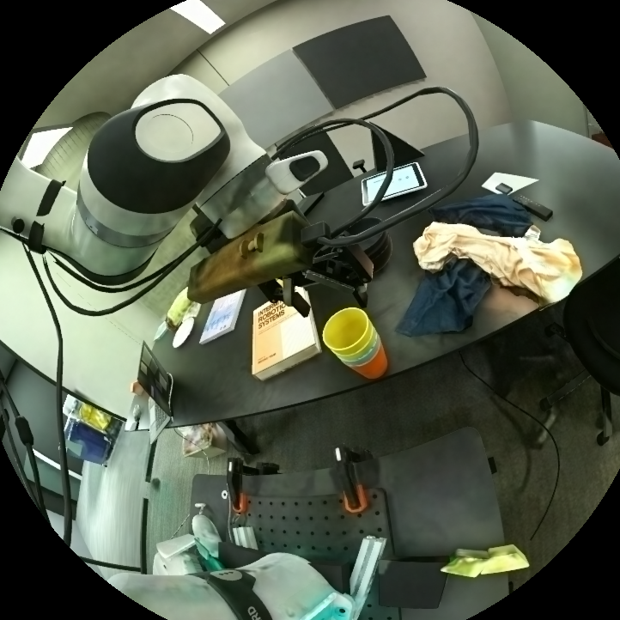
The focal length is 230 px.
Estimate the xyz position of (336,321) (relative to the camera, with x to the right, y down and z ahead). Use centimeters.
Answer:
(4.4, 2.0, 39.4)

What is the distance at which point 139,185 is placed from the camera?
8.9 centimetres

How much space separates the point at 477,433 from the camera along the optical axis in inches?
8.87

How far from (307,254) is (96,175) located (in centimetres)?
14.0

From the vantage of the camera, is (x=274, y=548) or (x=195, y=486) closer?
(x=274, y=548)

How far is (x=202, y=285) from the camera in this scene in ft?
0.633

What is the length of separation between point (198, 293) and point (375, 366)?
0.305 meters

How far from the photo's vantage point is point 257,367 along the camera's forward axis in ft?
1.869

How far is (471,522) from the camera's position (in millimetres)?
151

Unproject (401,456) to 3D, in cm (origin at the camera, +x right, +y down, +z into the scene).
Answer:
(12.7, 20.5, 26.6)

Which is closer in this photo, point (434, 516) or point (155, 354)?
point (434, 516)

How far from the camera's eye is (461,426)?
79.0cm

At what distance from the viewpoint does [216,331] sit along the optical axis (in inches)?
34.32

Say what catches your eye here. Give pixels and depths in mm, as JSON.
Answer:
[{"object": "dark blue cloth", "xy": [449, 304], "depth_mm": 412}, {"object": "yellow cup", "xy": [355, 325], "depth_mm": 401}, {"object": "peach cloth", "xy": [520, 271], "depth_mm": 322}]

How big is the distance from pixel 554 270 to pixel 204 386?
1.037 meters

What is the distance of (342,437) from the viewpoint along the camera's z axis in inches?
42.50

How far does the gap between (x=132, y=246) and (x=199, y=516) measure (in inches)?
18.97

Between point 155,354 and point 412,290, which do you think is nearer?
point 412,290
